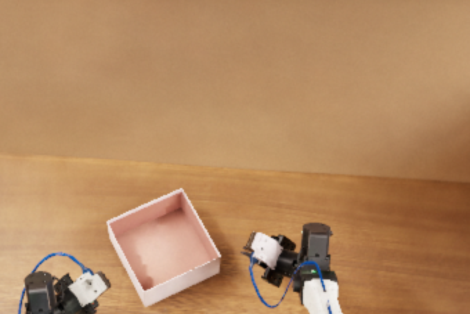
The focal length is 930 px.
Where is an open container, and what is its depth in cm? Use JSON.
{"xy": [180, 249], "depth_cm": 215.6}
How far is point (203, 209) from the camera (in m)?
2.205
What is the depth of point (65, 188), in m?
2.234
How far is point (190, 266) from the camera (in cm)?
213.7
